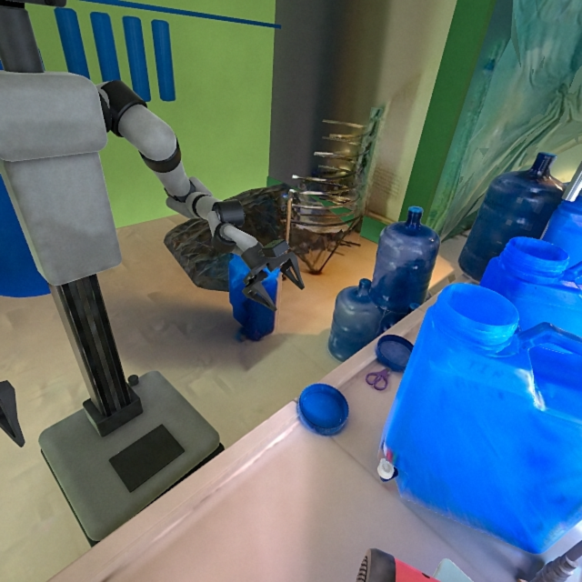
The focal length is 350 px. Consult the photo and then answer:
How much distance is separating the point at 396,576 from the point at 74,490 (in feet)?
3.879

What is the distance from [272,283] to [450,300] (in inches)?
51.02

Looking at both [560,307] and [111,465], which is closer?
[560,307]

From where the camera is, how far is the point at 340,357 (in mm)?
1870

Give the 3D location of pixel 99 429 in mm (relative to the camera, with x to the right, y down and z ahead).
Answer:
(-663, 480, 1214)

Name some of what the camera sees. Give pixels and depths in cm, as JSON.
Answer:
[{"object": "blue jerrycan", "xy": [512, 446], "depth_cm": 51.4}, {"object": "blue lid", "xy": [326, 411], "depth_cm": 82.5}, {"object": "water bottle", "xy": [410, 282], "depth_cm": 152.2}]

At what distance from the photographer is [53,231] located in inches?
28.70

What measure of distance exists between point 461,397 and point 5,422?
0.648 metres

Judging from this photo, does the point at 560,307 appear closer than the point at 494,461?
No

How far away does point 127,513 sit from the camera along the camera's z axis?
1075 mm

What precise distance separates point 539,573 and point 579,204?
0.928m

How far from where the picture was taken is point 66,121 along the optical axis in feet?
2.098

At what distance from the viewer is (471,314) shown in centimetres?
58.2

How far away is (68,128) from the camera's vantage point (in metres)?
0.646

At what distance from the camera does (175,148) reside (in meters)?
0.773

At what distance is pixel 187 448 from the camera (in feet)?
4.043

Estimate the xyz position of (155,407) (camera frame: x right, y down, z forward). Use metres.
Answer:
(-0.526, 0.452, 1.358)

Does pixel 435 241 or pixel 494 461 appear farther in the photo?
pixel 435 241
